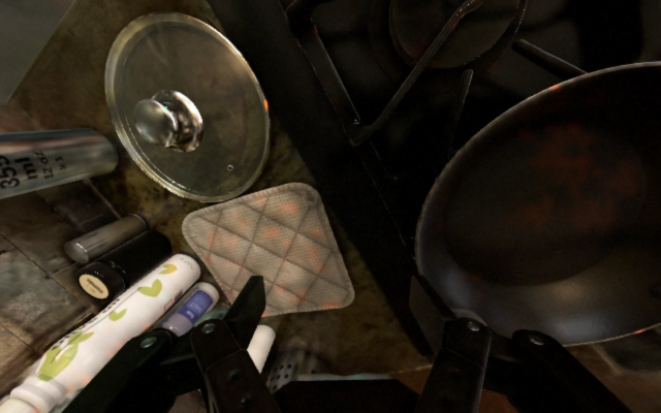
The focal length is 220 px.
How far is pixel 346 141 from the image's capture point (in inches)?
9.40

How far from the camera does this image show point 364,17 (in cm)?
19.6

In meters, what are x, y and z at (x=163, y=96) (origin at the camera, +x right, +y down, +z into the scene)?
(-0.164, -0.108, 0.220)

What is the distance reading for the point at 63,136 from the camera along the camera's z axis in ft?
0.793

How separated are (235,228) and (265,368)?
310 millimetres

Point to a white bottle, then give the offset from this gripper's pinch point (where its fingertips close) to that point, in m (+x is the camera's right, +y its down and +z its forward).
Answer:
(146,304), offset (-0.223, 0.070, 0.120)

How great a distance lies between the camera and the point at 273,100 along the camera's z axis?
234 mm

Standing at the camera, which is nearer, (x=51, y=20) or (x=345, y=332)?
(x=345, y=332)

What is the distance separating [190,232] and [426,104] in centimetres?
33.2

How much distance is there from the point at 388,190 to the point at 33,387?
35.0 centimetres

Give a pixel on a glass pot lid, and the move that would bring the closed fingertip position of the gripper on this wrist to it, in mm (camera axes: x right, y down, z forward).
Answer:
(177, 67), offset (-152, -180, 70)

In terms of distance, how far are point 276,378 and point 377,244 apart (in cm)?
28.2

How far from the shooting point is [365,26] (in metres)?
0.198

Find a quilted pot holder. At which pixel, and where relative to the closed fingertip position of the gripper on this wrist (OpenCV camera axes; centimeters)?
[310, 271], offset (-3.2, 4.3, 16.4)

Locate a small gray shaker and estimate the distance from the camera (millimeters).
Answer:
(94, 242), 271 millimeters

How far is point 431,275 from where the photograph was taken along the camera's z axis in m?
0.189

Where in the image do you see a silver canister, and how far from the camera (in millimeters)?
(53, 163), 227 millimeters

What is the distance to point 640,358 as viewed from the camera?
0.257m

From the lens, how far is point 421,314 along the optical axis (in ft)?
0.378

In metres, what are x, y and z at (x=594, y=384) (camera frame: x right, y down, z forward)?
(0.075, 0.051, 0.063)

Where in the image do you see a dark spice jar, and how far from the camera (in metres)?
(140,249), 0.299 metres

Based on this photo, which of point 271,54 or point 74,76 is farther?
point 74,76

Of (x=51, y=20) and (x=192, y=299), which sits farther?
(x=51, y=20)
